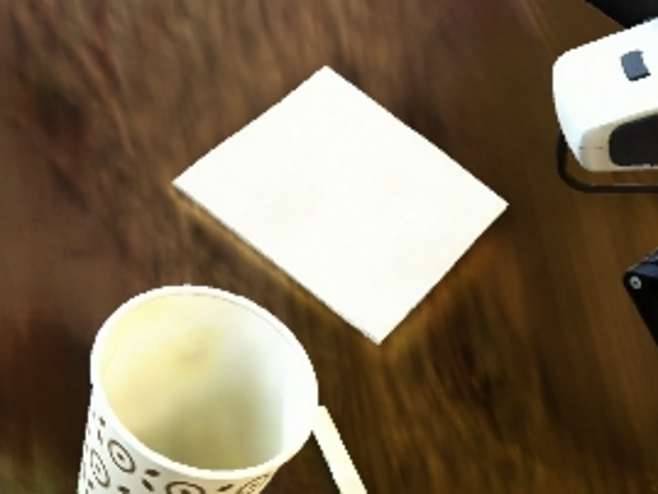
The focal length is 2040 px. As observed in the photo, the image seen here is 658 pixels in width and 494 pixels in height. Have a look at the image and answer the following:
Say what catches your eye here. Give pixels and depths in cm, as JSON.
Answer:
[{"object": "white napkin", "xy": [343, 206], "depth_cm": 99.0}, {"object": "white paper cup", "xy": [226, 414], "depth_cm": 83.2}]

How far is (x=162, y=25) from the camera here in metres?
1.037

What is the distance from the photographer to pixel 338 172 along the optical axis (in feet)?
3.291

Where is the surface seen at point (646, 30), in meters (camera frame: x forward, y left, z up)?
(0.815, -0.127, 0.086)

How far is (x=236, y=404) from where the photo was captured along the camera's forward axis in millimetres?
826

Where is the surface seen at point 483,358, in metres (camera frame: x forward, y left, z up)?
(0.961, -0.073, -0.053)

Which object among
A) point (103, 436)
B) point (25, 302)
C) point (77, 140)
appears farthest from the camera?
point (77, 140)

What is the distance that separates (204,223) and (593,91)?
0.242m

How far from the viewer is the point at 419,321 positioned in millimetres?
964

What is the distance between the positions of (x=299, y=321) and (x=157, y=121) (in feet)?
0.423

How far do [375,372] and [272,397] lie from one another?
0.449ft

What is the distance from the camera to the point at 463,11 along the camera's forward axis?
3.638 ft

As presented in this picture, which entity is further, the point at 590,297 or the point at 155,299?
the point at 590,297

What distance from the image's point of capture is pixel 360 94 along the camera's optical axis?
1.039 meters

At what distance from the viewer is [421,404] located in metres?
0.933

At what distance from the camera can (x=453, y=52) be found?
1086 millimetres

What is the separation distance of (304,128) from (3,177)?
0.156m
